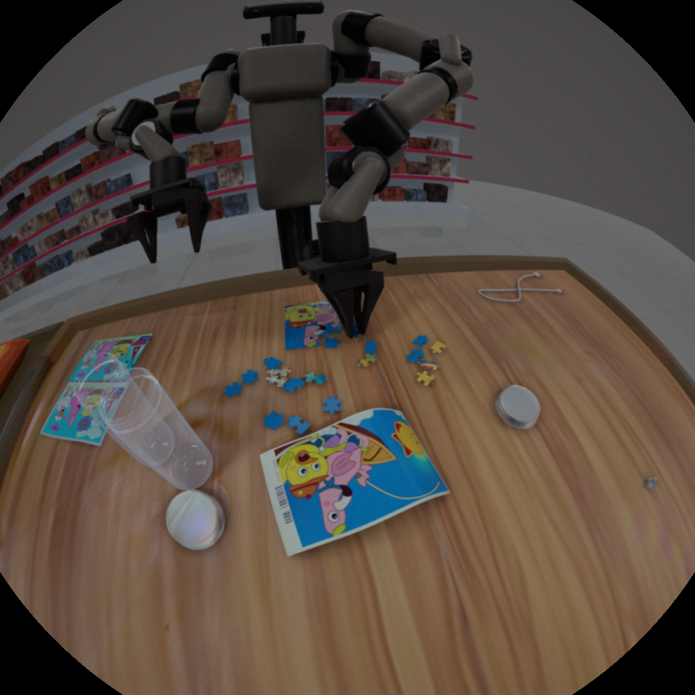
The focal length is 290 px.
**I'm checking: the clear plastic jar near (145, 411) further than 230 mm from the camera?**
No.

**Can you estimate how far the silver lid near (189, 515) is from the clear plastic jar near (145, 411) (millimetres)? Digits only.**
111

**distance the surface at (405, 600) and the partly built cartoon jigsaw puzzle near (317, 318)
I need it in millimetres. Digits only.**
357

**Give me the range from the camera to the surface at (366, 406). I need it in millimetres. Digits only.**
299

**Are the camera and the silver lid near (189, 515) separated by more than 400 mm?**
No.

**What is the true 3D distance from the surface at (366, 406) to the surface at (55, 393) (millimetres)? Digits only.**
504

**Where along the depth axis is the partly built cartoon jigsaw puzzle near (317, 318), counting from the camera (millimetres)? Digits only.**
408

